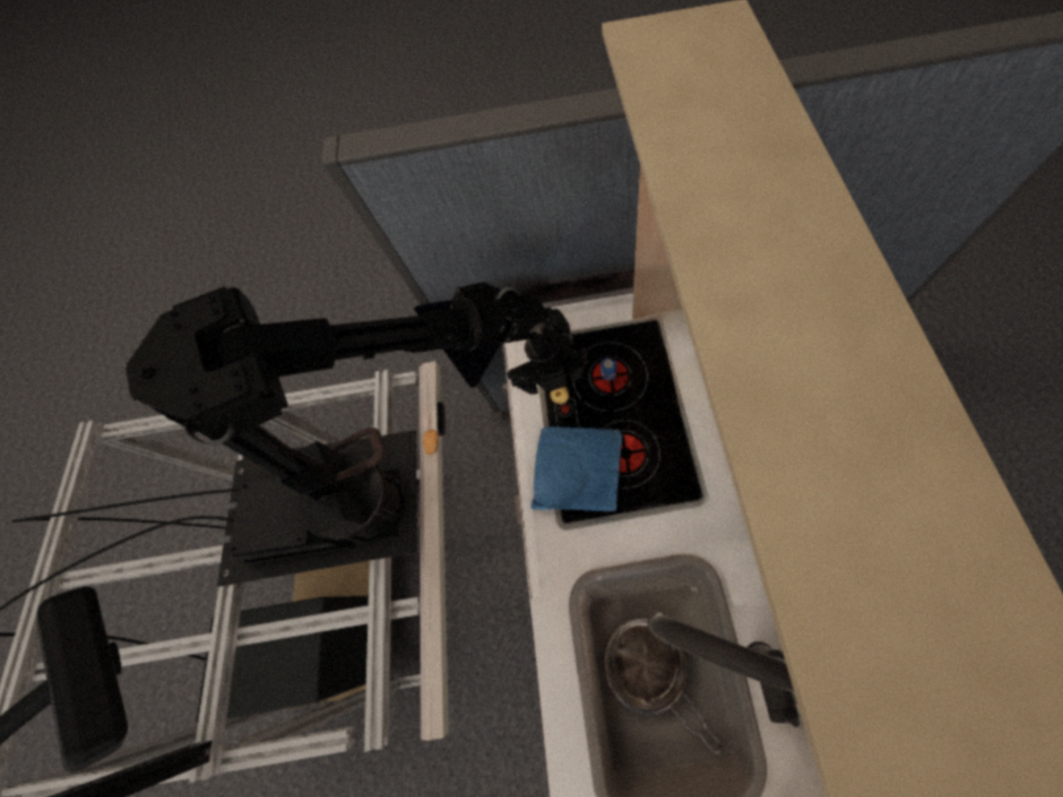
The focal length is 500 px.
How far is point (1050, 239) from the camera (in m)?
1.502
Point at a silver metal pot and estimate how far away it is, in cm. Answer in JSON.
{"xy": [639, 658], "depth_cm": 61.8}
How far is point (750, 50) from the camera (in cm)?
35.6
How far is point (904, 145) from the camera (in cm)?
69.3
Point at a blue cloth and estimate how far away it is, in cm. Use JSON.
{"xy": [561, 467], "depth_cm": 66.1}
